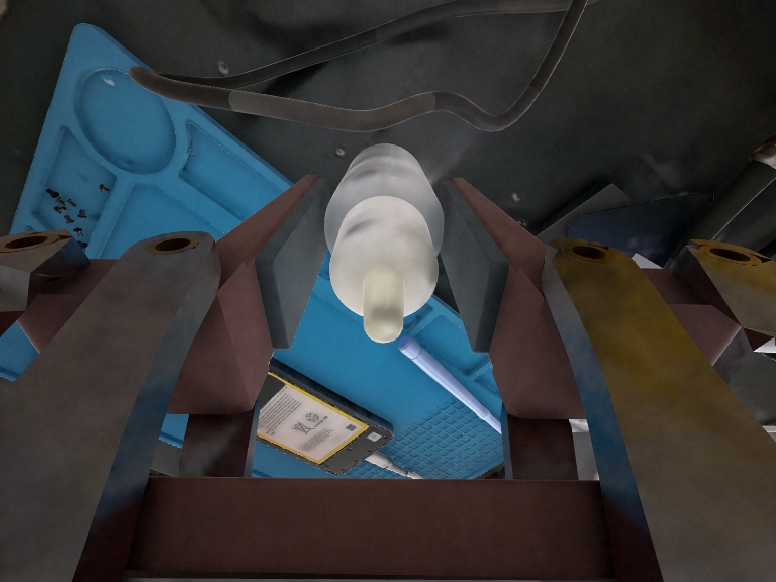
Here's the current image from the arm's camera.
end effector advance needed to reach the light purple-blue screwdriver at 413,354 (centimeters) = 4.1
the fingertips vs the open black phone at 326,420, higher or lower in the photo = higher
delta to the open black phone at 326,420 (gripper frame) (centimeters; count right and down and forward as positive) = -4.3, 17.0, 4.7
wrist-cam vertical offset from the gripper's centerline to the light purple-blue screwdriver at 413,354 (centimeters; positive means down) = 10.1
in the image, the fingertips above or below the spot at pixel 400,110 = below
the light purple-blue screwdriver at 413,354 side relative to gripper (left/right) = right
